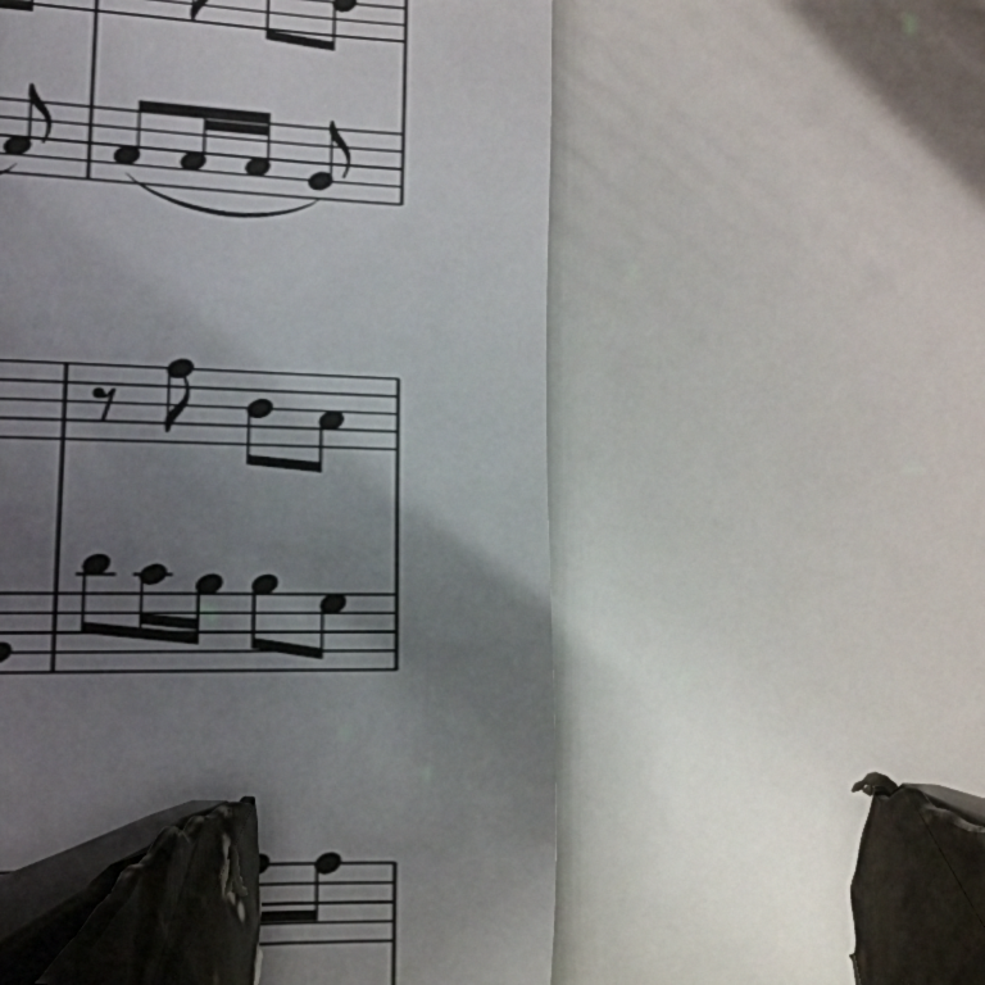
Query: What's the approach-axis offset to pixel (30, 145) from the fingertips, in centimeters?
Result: About 4.0cm.
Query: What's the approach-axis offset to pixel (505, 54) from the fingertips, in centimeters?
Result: About 5.2cm.
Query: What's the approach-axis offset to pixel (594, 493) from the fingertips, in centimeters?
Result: About 4.3cm.
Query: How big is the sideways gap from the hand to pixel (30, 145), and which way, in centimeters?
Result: It comes to 4.6cm to the left.
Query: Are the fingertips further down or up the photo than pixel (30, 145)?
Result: In the photo, the fingertips appear further down.
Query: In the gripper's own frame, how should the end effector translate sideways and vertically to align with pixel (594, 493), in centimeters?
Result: You'd move 0.6cm to the right and 1.5cm up.
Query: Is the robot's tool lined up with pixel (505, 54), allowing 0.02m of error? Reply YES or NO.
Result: NO
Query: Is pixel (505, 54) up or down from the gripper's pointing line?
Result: It's up in the gripper's frame.
